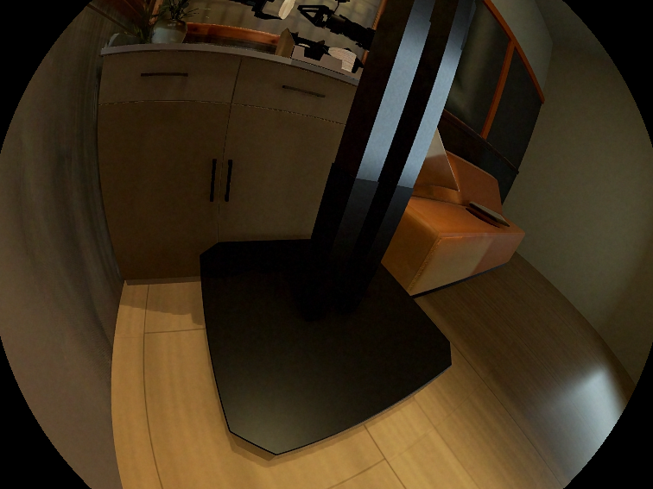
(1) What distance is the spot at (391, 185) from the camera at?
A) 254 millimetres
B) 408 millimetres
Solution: B
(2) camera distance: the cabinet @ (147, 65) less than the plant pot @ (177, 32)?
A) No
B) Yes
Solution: B
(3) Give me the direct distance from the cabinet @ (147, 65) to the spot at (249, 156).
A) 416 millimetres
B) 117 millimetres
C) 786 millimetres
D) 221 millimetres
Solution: A
